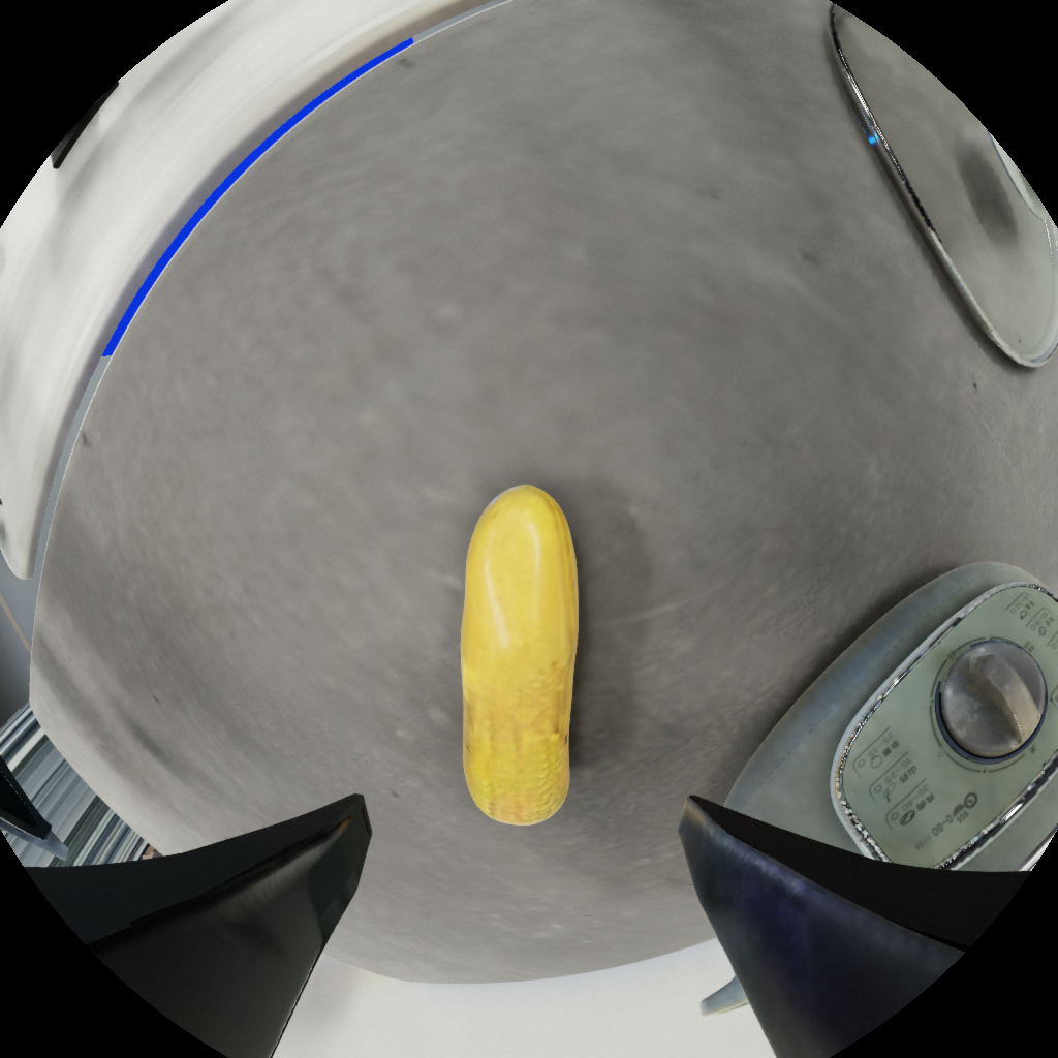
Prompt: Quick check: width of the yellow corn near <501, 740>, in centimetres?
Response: 3.3

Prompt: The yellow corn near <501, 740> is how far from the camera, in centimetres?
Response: 11.6

